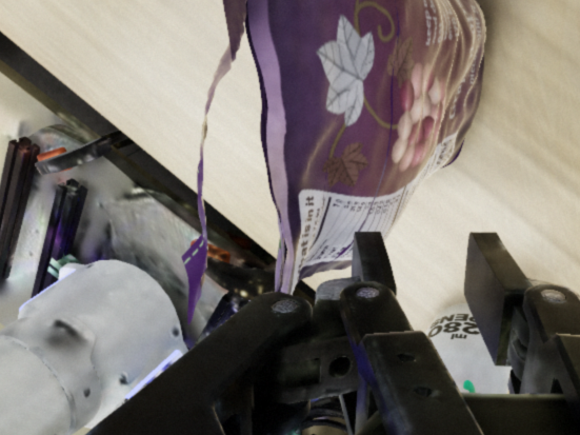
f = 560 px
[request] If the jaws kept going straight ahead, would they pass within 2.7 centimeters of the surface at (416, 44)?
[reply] no
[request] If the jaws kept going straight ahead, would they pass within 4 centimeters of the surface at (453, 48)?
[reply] no
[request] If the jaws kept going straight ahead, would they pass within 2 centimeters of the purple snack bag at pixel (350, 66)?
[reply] no
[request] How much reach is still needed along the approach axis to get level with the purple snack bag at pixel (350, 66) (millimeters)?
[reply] roughly 72 millimeters
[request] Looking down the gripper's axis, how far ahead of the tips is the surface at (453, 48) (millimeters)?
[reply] roughly 146 millimeters
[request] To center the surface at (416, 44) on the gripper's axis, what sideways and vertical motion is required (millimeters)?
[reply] 9 millimeters right, 50 millimeters up
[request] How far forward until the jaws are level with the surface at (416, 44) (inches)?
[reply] roughly 4.1 inches
